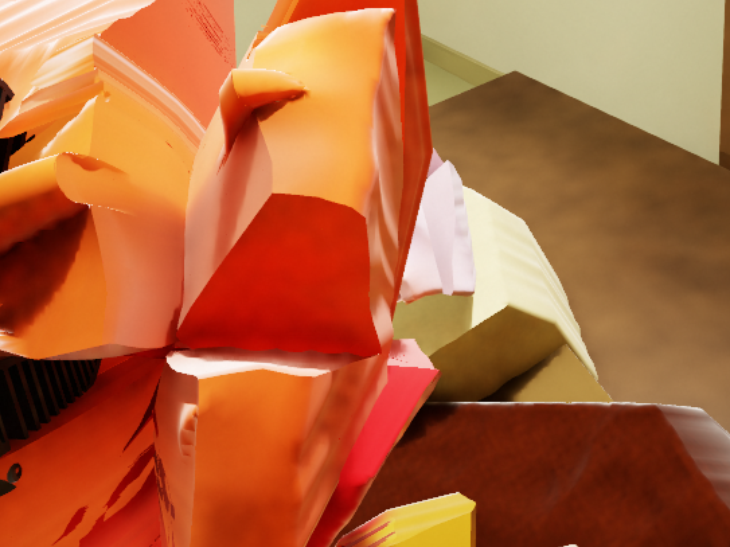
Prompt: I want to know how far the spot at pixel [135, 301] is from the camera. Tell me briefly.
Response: Close to 14.6 centimetres.

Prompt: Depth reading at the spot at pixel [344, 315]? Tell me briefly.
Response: About 16.9 centimetres from the camera.

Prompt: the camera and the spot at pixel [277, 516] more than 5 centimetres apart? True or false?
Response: True.

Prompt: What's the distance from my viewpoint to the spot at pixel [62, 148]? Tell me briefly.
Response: 14.3 centimetres.

